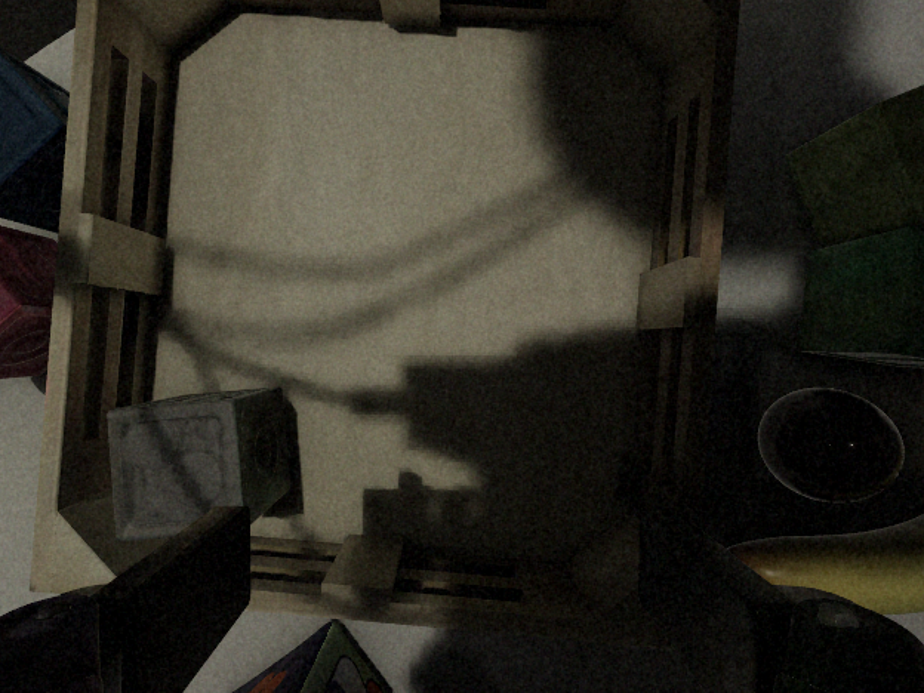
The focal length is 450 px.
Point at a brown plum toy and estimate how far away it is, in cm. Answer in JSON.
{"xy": [838, 462], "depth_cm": 19.1}
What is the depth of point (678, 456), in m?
0.188
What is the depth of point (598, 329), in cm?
23.2
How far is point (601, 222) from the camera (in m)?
0.232
